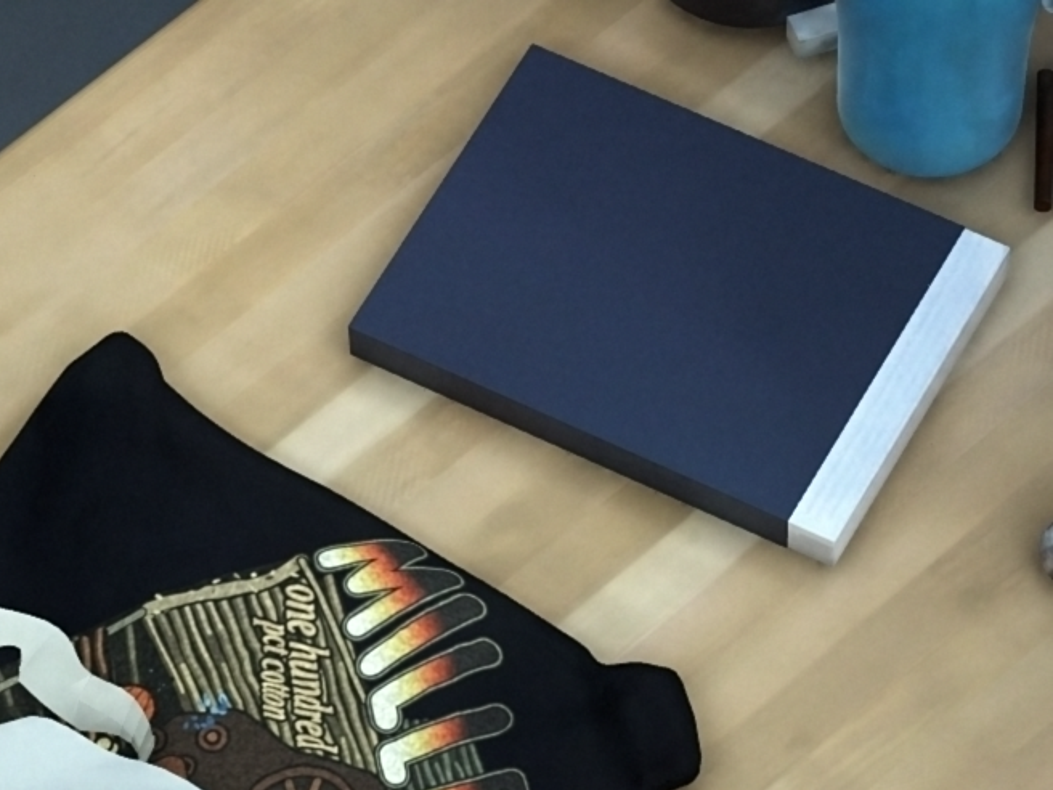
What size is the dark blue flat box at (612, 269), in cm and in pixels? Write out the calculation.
Physical span ≈ 21.2 cm
Edges: (435, 191), (927, 410)
Apparent span = sqrt((927 - 435)^2 + (410 - 191)^2) = 539 px
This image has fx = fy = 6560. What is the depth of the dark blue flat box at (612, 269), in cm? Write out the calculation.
Depth = focal length * physical span / apparent span = 6560 * 21.2 / 539 = 258.0 cm
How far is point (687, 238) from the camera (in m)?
2.515
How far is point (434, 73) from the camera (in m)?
2.586
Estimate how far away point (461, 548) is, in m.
2.475
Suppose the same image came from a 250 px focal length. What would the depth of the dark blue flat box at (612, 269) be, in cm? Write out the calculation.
Depth = focal length * physical span / apparent span = 250 * 21.2 / 539 = 9.8 cm
